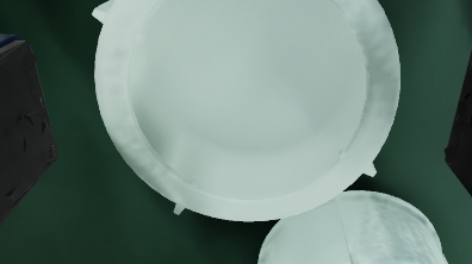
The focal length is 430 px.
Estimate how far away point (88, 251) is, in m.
0.16
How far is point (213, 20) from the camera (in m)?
0.11
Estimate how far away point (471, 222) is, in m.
0.16
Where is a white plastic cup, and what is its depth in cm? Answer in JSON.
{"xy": [248, 88], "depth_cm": 12.2}
